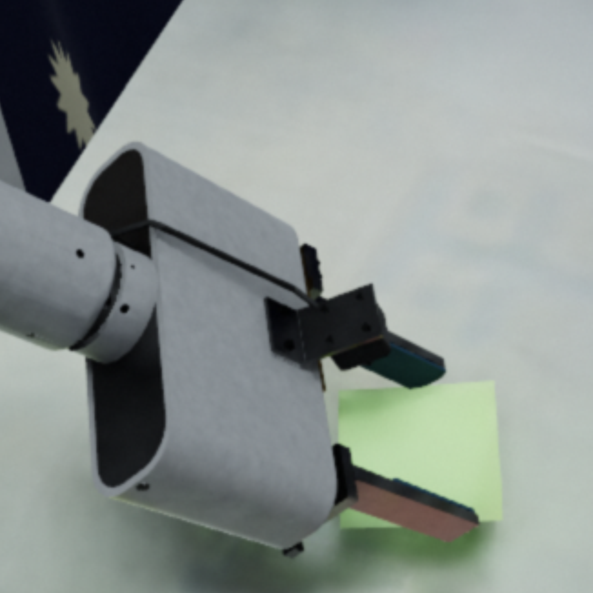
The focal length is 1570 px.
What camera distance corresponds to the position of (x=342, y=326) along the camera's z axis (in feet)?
2.12

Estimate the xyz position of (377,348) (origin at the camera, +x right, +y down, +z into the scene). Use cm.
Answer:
(3.3, 2.1, 64.5)

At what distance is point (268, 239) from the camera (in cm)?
68.1

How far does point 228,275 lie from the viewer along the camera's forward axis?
644 millimetres

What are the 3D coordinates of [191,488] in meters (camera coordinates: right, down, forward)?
(-0.039, 0.071, 0.581)

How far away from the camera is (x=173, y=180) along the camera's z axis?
652mm

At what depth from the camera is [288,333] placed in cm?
64.6

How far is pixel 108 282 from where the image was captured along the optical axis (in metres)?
0.59

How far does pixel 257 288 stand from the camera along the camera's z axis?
0.65 meters

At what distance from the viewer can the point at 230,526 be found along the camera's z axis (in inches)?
23.91

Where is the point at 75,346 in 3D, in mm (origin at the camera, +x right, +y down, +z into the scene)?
(-86, 19, 608)

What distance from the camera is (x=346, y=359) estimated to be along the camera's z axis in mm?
648

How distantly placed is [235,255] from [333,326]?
0.167 ft
